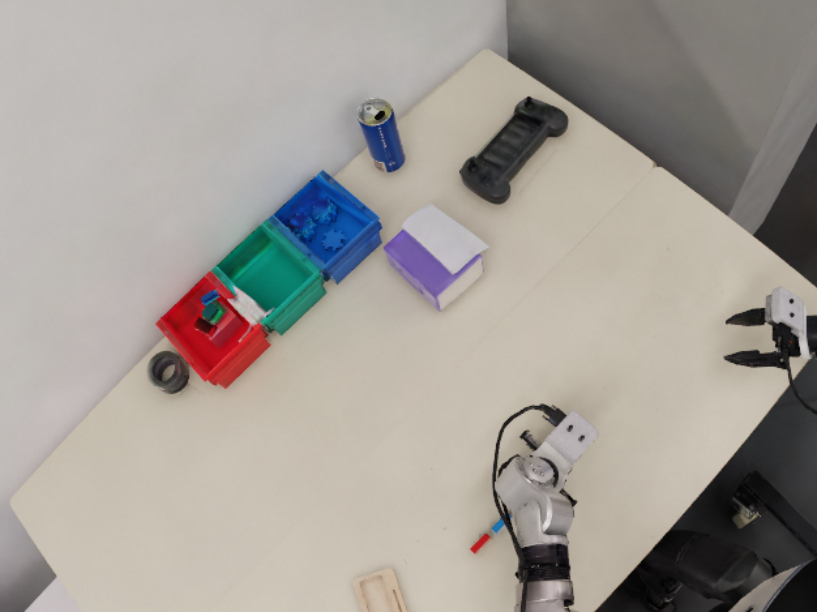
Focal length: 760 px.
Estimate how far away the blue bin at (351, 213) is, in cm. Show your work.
Real size ≈ 12.2 cm
Opposite edges: (302, 252), (358, 199)
Size in the image = sqrt((358 - 302)^2 + (252 - 199)^2) = 77 px
Depth = focal length * real size / size in the image = 760 * 12.2 / 77 = 120.4 cm
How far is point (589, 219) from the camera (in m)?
1.20
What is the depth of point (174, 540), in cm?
113.6
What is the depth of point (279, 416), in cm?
117.1
